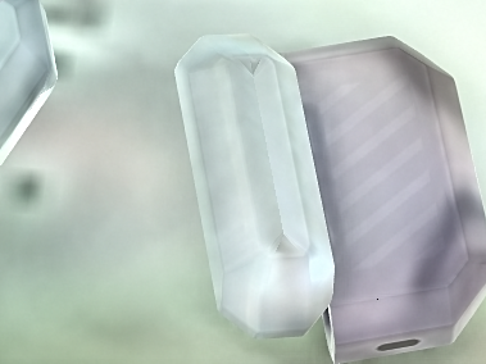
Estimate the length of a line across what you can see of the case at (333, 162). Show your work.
Physical span ≈ 5.8 cm
Edge pixels: (313, 47), (369, 358)
Span in the image = √((369 − 313)² + (358 − 47)²) = 316 px
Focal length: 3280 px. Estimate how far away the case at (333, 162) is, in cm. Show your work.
Depth = focal length × physical span ÷ span in the image = 3280 × 5.8 ÷ 316 = 60.2 cm
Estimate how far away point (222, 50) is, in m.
0.578
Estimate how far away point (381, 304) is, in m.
0.572
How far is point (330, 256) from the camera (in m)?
0.567
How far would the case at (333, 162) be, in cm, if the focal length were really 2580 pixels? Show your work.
Depth = focal length × physical span ÷ span in the image = 2580 × 5.8 ÷ 316 = 47.4 cm
